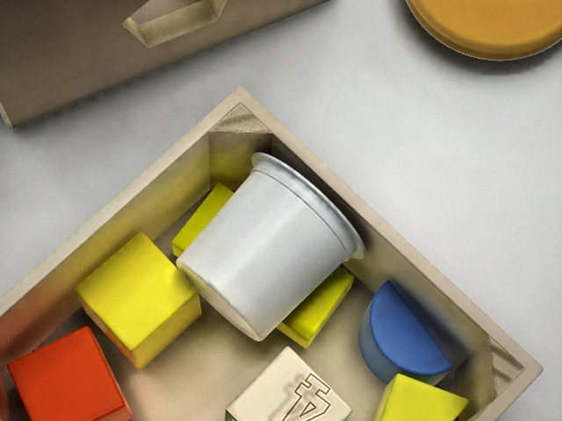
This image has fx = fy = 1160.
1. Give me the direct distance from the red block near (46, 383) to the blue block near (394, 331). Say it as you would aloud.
five inches
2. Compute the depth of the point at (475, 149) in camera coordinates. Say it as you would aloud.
seventeen inches
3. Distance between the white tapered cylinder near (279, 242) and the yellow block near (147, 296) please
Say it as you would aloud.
two inches
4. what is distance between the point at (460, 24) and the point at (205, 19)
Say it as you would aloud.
four inches
